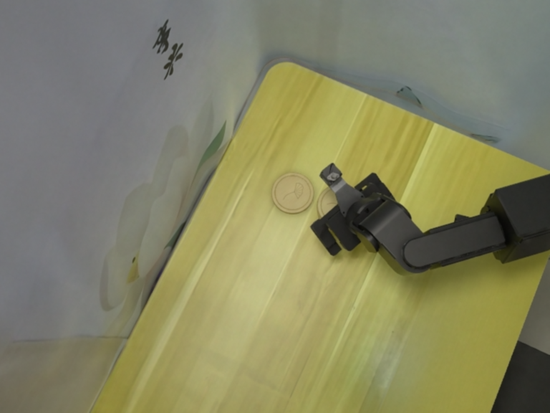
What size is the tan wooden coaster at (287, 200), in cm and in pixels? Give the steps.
Physical size ≈ 7.7 cm
Opposite edges: (271, 193), (314, 193)
Apparent size = 314 − 271 = 43 px
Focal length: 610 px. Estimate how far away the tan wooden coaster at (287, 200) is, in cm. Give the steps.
Depth = focal length × physical size / apparent size = 610 × 7.7 / 43 = 109.2 cm
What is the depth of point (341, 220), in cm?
98.4
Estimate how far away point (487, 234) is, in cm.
87.9
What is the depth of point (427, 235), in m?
0.878
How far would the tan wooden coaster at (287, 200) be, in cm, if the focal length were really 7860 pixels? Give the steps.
Depth = focal length × physical size / apparent size = 7860 × 7.7 / 43 = 1407.5 cm
